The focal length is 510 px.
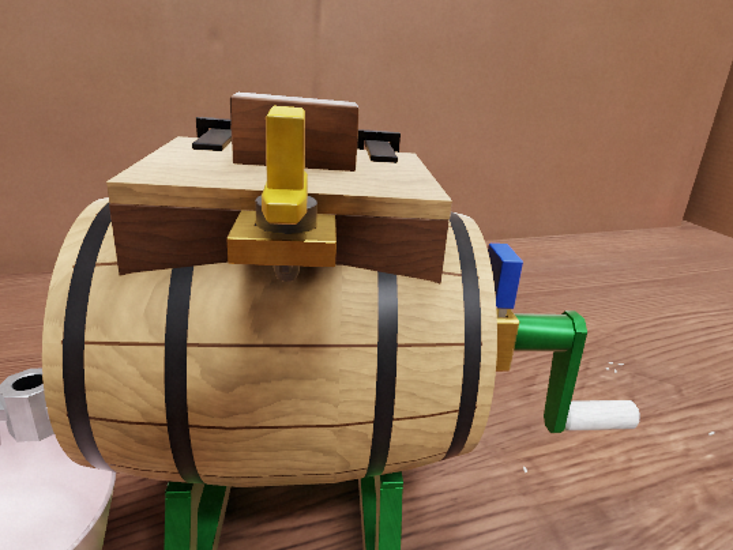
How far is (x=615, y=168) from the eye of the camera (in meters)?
0.750

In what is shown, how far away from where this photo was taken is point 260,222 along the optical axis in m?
0.153

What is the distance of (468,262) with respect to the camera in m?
0.194

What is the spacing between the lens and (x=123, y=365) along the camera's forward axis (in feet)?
0.562

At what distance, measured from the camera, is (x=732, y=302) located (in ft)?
1.877

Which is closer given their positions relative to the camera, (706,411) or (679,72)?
(706,411)

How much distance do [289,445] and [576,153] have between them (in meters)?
0.669

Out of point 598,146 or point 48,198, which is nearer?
point 48,198

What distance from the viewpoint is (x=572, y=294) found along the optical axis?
22.33 inches

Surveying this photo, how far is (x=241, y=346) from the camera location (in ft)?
0.558

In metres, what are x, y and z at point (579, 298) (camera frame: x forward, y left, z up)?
(0.558, -0.241, -0.027)

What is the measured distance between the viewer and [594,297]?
0.564 m

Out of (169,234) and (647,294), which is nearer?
(169,234)

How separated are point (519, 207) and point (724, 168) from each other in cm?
40.8

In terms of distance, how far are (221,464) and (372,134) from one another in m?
0.158

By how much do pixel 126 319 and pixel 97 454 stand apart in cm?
5.3

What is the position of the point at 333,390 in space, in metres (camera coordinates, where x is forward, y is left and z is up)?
(0.174, 0.010, -0.039)
